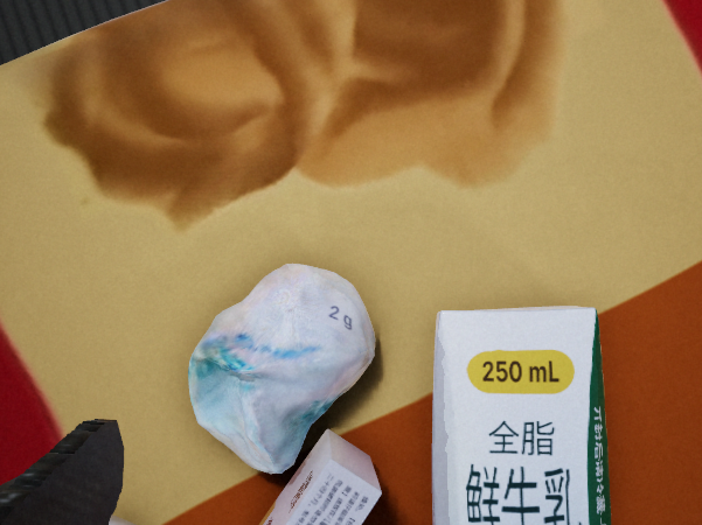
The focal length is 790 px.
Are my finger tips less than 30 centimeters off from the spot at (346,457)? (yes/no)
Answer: yes
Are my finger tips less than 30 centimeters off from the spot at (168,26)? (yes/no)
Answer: yes
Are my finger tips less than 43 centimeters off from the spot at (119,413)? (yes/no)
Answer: yes
